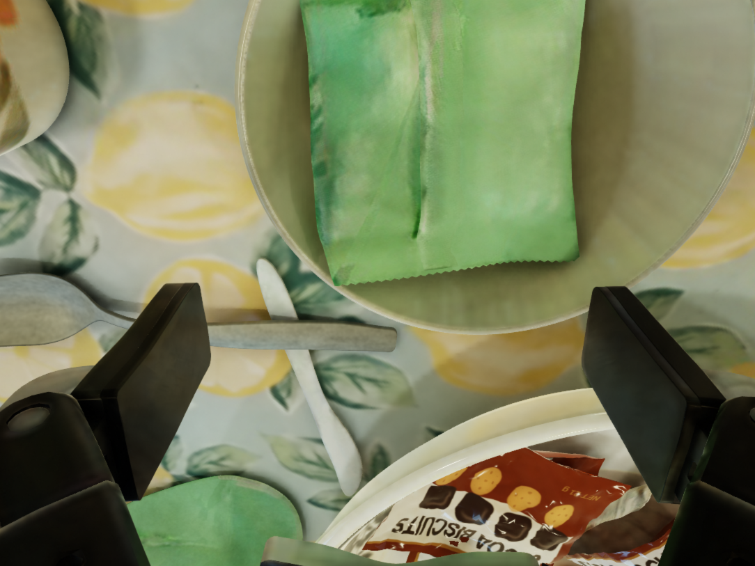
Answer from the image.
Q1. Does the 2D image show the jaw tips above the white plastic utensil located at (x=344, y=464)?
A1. Yes.

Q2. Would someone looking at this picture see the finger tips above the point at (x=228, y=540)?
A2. Yes.

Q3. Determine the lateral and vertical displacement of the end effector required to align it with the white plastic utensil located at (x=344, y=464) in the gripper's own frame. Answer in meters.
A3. 0.025m left, then 0.165m down.

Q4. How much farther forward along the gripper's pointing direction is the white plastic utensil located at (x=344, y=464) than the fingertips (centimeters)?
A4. Approximately 10.4cm.

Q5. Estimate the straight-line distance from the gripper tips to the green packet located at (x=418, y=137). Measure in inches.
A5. Approximately 2.0in.

